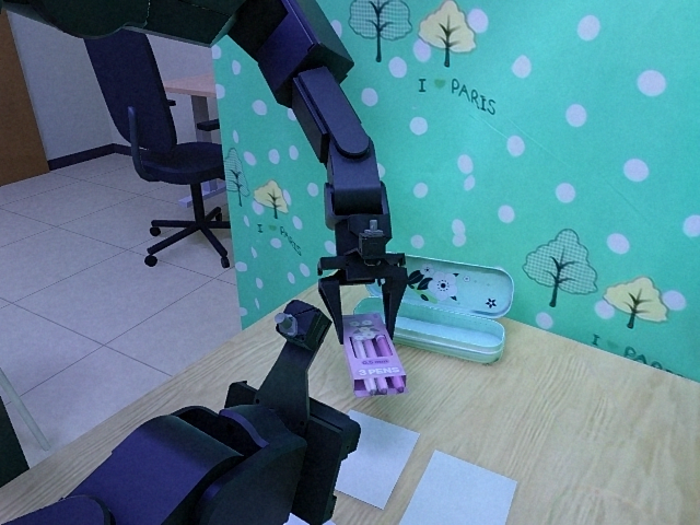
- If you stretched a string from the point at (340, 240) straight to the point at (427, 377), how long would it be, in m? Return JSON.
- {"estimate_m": 0.219}
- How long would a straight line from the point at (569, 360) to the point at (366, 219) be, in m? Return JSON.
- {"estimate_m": 0.354}
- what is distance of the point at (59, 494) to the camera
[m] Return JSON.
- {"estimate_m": 0.522}
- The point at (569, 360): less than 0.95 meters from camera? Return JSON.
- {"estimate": true}
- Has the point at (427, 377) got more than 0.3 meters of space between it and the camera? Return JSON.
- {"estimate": true}
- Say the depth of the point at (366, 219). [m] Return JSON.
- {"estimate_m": 0.615}
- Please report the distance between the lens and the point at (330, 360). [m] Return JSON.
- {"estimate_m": 0.715}
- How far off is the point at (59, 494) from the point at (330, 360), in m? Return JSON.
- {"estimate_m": 0.343}
